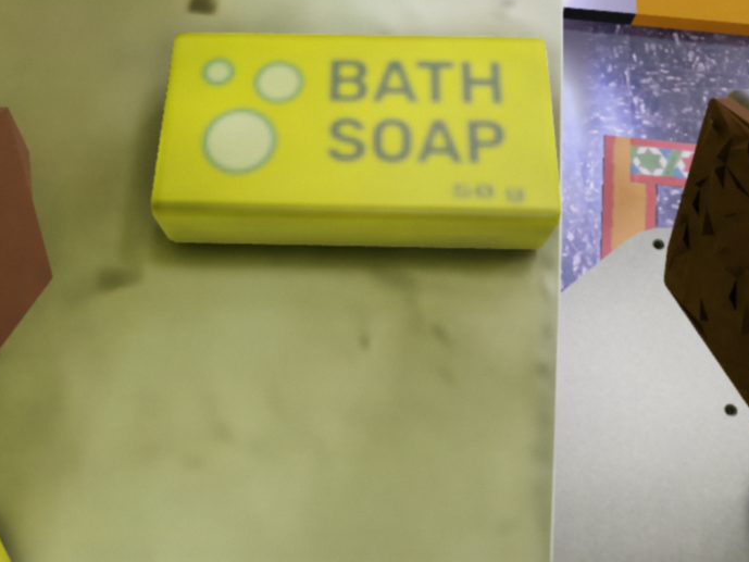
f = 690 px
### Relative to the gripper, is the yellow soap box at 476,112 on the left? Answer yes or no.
no

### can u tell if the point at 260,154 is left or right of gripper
left

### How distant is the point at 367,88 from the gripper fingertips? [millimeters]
roughly 40 millimeters

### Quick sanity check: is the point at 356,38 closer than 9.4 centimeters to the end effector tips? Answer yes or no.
yes

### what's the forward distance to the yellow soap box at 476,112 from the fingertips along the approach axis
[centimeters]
roughly 3.6 centimeters

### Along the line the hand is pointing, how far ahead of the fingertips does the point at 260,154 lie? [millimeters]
roughly 29 millimeters

